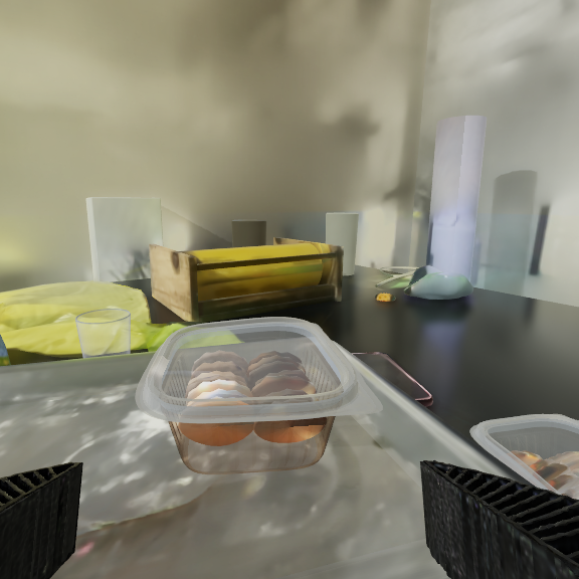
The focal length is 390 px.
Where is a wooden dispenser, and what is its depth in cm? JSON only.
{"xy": [182, 299], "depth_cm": 82.3}
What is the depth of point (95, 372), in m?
0.314
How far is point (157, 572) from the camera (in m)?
0.153
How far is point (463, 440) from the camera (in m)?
0.207
